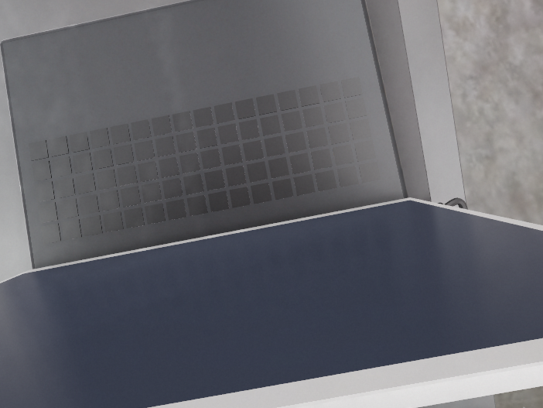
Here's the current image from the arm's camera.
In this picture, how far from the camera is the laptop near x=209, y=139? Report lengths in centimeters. About 31.1 cm
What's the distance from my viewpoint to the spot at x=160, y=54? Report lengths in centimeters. About 31.6 cm
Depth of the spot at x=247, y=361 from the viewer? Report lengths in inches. About 3.5 in
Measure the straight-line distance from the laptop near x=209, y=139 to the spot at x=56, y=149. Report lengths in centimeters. About 13.8 cm
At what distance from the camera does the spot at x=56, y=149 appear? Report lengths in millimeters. About 316 mm
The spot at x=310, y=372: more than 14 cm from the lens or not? No
